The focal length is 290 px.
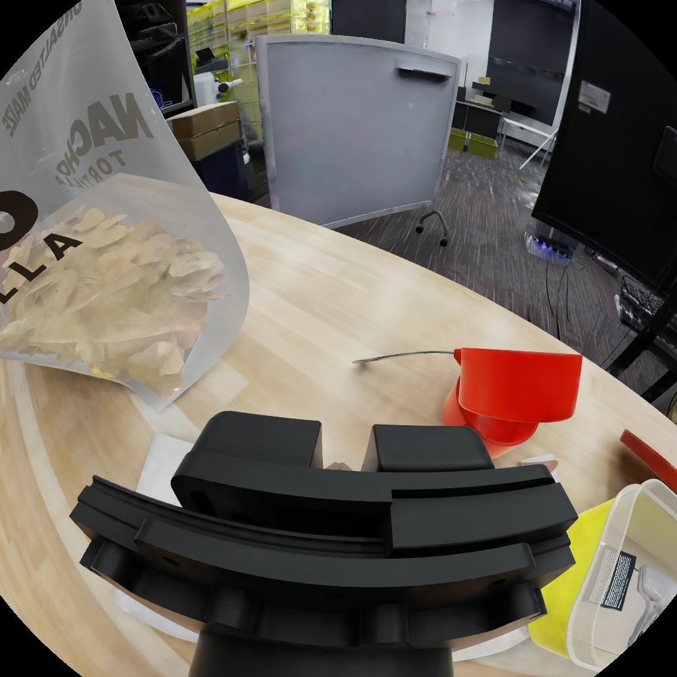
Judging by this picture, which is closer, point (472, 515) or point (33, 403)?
point (472, 515)

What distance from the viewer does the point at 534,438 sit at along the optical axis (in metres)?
0.178

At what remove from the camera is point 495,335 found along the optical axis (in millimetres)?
240

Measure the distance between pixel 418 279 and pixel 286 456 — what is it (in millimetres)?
272

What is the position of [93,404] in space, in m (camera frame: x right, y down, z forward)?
(-0.212, 0.057, 0.186)

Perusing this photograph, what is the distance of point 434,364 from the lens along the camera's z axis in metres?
0.221

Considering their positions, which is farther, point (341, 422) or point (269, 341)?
point (269, 341)

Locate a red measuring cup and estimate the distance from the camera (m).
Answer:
(512, 398), 0.116 m

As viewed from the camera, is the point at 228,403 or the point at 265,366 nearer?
the point at 228,403

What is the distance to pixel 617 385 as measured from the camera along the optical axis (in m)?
0.202

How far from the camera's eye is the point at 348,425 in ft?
0.622

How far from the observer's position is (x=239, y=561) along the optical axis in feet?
0.077

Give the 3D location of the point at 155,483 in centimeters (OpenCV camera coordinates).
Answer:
(-12.2, 9.7, 15.2)

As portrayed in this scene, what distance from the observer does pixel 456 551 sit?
0.028 metres

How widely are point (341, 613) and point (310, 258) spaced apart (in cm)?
30.2

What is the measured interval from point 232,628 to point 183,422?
0.193m

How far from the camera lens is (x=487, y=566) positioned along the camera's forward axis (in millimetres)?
23

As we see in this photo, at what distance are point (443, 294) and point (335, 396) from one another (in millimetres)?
151
